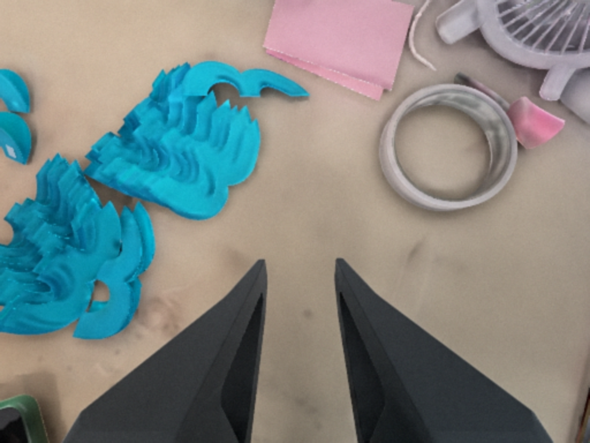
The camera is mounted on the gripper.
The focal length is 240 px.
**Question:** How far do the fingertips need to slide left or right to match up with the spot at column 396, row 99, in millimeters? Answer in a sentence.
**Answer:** Laterally, the spot at column 396, row 99 lies away from the gripper tips by 80 millimeters right.

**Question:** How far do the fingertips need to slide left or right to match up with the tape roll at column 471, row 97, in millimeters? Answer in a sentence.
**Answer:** Laterally, the tape roll at column 471, row 97 lies away from the gripper tips by 127 millimeters right.

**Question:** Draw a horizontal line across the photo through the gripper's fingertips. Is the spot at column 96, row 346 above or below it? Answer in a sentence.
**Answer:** The spot at column 96, row 346 appears below the gripper's fingertips in the photo.

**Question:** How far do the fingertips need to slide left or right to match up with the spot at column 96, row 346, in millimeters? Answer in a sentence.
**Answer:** Laterally, the spot at column 96, row 346 lies away from the gripper tips by 147 millimeters left.

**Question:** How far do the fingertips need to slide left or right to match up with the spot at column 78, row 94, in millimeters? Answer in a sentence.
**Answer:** Laterally, the spot at column 78, row 94 lies away from the gripper tips by 185 millimeters left.

